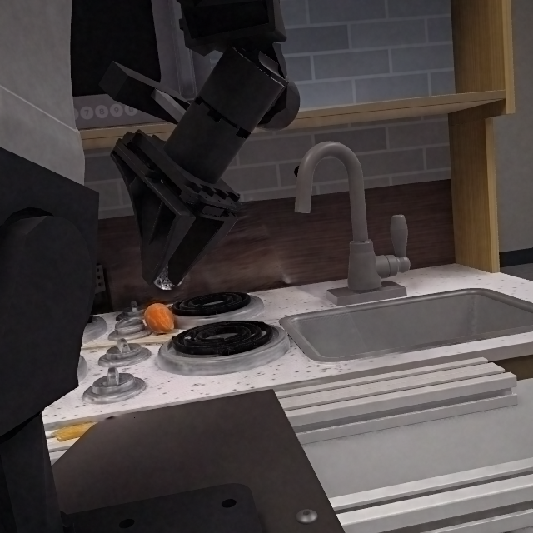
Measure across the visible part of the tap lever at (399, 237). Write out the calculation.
Physical size ≈ 5.6 cm
Endpoints: (399, 214), (399, 257)
Size in the image = 257 - 214 = 43 px
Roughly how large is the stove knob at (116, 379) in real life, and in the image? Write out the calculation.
Physical size ≈ 3.5 cm
Endpoints: (92, 384), (133, 376)
Size in the image = sqrt((133 - 92)^2 + (384 - 376)^2) = 42 px
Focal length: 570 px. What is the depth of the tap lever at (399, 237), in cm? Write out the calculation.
Depth = focal length * physical size / size in the image = 570 * 5.6 / 43 = 74.2 cm
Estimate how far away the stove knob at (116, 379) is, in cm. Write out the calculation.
Depth = focal length * physical size / size in the image = 570 * 3.5 / 42 = 47.5 cm
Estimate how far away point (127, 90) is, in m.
0.498
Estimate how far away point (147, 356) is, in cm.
58.1
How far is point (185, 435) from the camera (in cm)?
31.9
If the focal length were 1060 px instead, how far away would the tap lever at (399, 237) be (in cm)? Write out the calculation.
Depth = focal length * physical size / size in the image = 1060 * 5.6 / 43 = 138.0 cm
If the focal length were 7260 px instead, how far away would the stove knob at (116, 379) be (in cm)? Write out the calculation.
Depth = focal length * physical size / size in the image = 7260 * 3.5 / 42 = 605.0 cm
